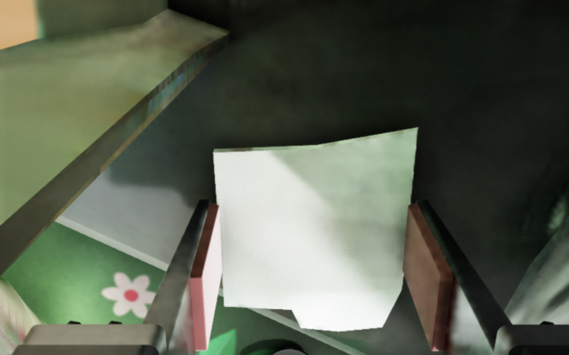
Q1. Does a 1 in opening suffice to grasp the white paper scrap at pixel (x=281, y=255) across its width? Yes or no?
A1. no

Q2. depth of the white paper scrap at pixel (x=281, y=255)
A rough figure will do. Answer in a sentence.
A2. From where the picture was taken, the white paper scrap at pixel (x=281, y=255) is about 7 in away.

